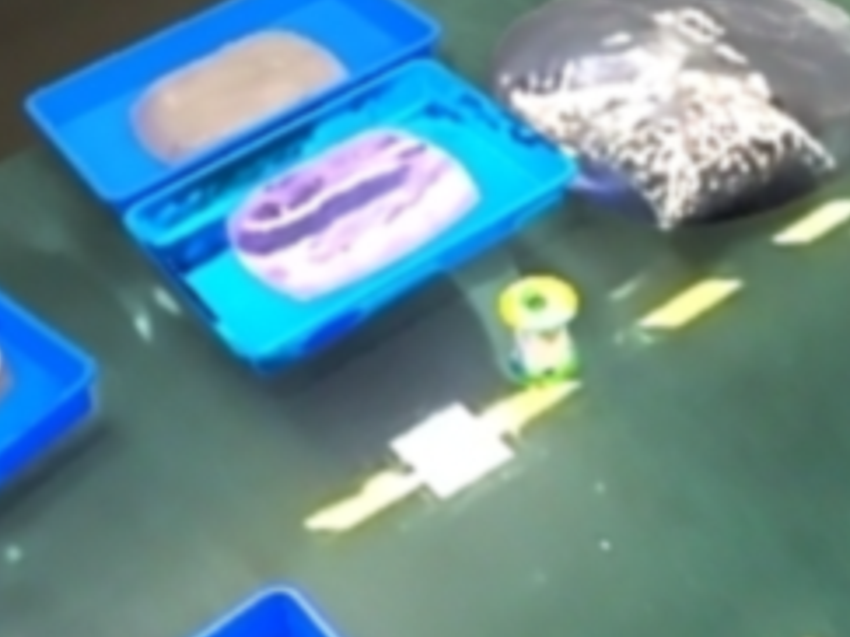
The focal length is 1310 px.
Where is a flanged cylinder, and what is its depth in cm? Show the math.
Location: (536, 344)
Edges: (538, 277), (538, 388)
Size in the image = 388 − 277 = 111 px
Physical size ≈ 10.5 cm
Distance from the camera = focal length × physical size / size in the image = 1310 × 10.5 / 111 = 123.9 cm
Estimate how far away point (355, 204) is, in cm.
139.3
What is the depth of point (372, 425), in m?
1.224
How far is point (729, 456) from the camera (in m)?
1.135
